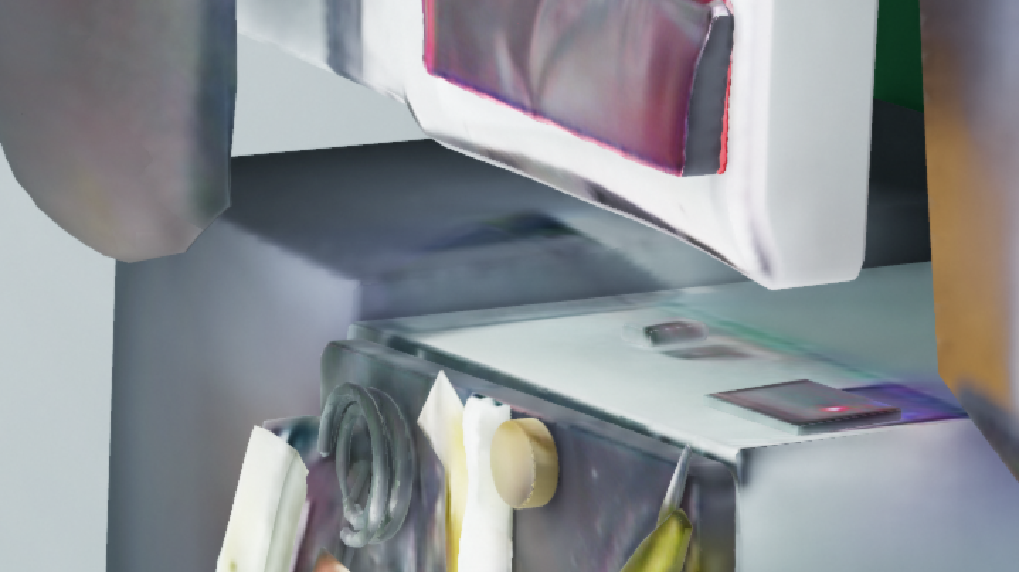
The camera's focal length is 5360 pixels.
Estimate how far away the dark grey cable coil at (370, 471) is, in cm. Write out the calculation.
Physical size ≈ 11.3 cm
Edges: (347, 382), (388, 539)
Size in the image = √((388 - 347)² + (539 - 382)²) = 162 px
Depth = focal length × physical size / size in the image = 5360 × 11.3 / 162 = 373.9 cm
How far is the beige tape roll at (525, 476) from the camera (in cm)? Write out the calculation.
Physical size ≈ 6.0 cm
Edges: (524, 417), (524, 507)
Size in the image = 507 - 417 = 90 px
Depth = focal length × physical size / size in the image = 5360 × 6.0 / 90 = 357.3 cm
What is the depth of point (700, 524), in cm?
340.5
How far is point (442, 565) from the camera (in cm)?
369.5
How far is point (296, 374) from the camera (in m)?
3.932
